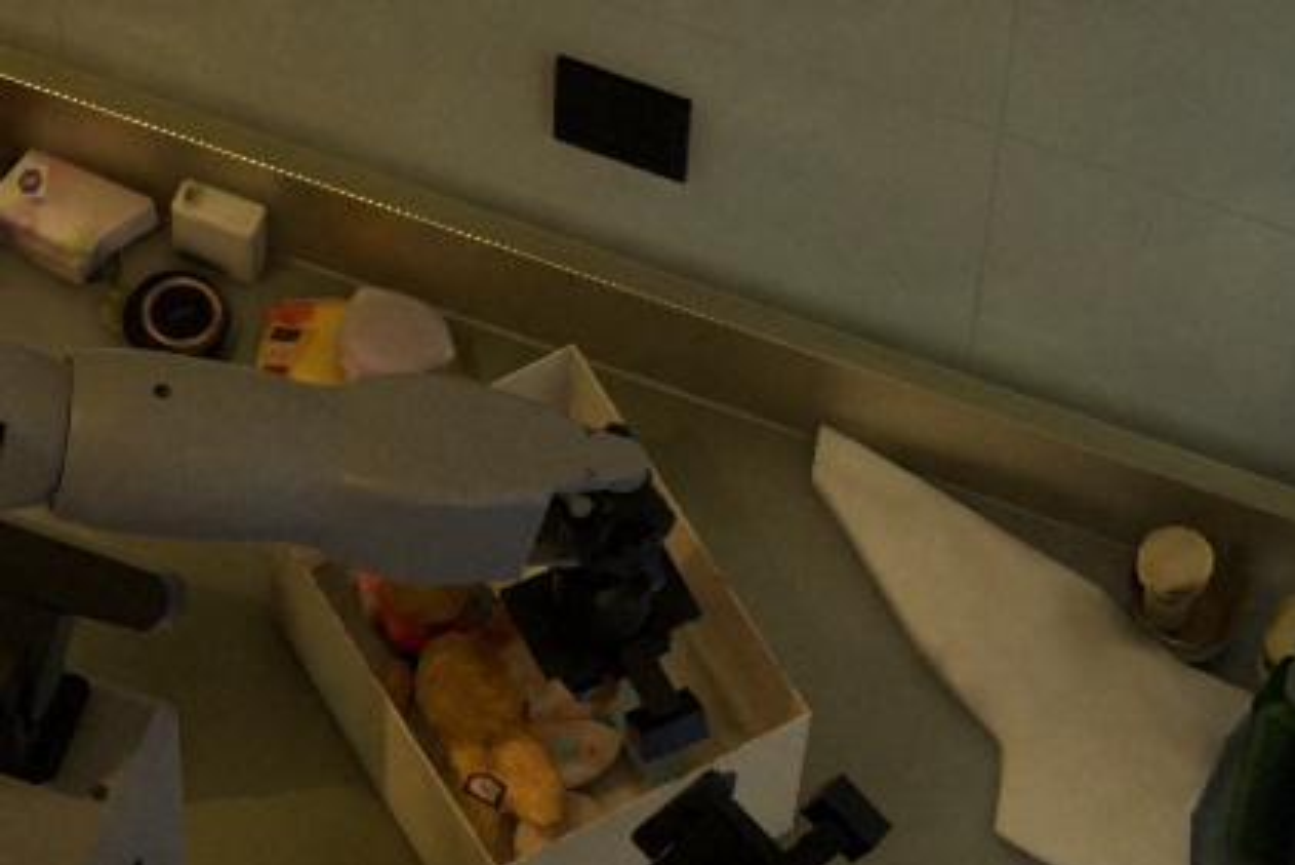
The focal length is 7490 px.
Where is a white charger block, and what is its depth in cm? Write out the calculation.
Location: (201, 229)
Opposite edges: (172, 214), (264, 247)
Size in pixels = sqrt((264 - 172)^2 + (247 - 214)^2) = 98 px
Actual size ≈ 6.1 cm
Depth = focal length * actual size / size in pixels = 7490 * 6.1 / 98 = 466.2 cm
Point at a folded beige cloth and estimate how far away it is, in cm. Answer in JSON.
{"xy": [1130, 721], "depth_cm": 459.1}
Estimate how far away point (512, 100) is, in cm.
454.4
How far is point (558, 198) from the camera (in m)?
4.625
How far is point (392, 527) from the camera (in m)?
4.236
